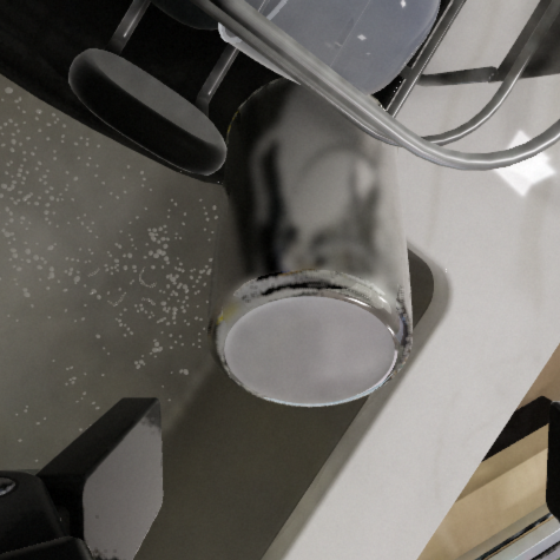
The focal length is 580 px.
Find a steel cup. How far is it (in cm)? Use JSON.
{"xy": [328, 318], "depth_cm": 14.4}
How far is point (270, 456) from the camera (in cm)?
37.7
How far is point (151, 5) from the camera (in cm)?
22.3
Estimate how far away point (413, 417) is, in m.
0.325
